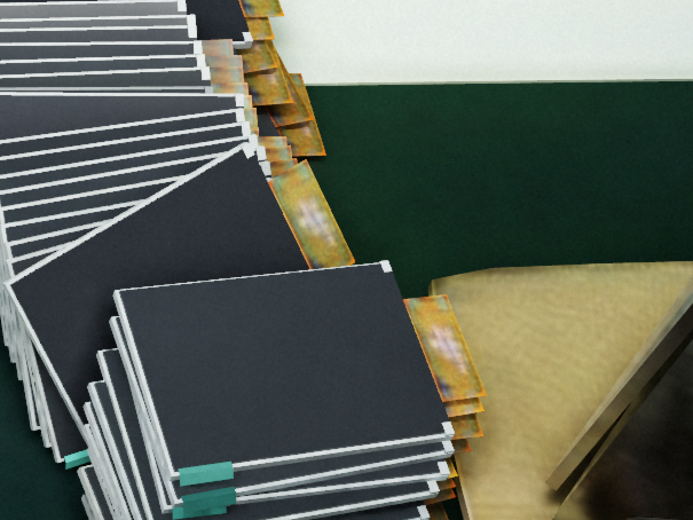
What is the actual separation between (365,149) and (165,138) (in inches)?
2.71

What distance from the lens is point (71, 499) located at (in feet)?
1.39

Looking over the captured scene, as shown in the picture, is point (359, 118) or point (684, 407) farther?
point (359, 118)

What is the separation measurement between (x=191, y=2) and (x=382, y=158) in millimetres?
59

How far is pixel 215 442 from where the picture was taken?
0.40m

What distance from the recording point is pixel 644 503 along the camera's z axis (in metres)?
0.43

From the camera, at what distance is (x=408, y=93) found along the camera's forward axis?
0.52 metres

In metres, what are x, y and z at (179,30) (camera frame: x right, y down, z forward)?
(-0.037, -0.051, 0.469)

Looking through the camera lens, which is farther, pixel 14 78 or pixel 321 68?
pixel 321 68

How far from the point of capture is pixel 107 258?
1.386 feet

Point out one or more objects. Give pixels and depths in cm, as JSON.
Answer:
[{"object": "cardboard box", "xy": [684, 314], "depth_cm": 38.5}, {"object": "stacked screen", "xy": [254, 341], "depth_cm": 41.8}]

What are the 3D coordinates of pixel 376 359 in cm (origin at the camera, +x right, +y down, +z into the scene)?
(0.6, 2.0, 42.5)

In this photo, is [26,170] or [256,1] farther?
[256,1]

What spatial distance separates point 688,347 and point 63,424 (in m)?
0.13

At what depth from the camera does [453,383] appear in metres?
0.43

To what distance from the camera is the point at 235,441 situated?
0.40 meters

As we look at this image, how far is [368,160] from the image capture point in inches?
19.67

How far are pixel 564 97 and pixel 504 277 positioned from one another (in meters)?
0.07
